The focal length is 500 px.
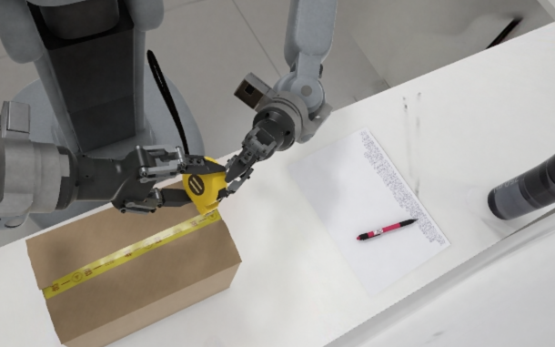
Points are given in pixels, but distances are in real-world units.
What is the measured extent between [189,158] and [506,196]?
2.316 ft

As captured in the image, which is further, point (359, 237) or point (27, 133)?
point (359, 237)

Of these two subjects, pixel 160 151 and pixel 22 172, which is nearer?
pixel 22 172

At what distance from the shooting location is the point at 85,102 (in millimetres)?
1092

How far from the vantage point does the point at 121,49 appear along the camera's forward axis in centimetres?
94.1

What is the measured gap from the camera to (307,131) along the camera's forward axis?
804 mm

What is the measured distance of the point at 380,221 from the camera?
1002mm

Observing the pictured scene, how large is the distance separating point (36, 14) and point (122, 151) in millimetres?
559

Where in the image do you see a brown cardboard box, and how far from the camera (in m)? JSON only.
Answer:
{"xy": [113, 297], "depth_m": 0.678}

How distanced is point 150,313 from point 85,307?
112mm

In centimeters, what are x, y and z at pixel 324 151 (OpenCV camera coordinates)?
(9.8, -4.5, 104.5)

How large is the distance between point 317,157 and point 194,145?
584 millimetres

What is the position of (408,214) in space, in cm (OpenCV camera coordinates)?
(26.7, 8.3, 102.1)

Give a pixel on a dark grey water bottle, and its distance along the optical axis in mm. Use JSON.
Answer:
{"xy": [535, 195], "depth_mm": 955}

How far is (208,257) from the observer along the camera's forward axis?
0.724m

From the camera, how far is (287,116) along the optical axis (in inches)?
29.94

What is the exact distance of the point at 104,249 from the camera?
0.701 metres

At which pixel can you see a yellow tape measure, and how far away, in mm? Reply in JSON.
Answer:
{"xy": [209, 186], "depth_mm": 626}

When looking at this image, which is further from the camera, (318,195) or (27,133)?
(318,195)

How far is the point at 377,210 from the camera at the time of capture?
1.011 metres
